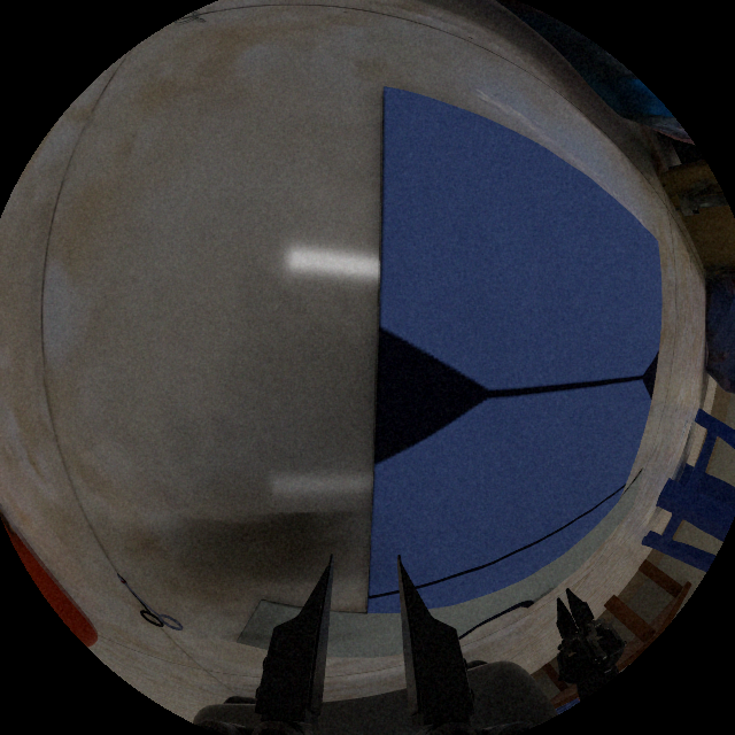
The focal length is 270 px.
Is the surface at 410,276 located at the right of the gripper, in this picture?
Yes.
Compute the lateral displacement of the surface at 402,238 from the center of the fingertips. Report lengths in centimetres.
Right: 1.4 centimetres.
my fingertips and the surface at 389,652, less than 40 centimetres apart?
Yes.
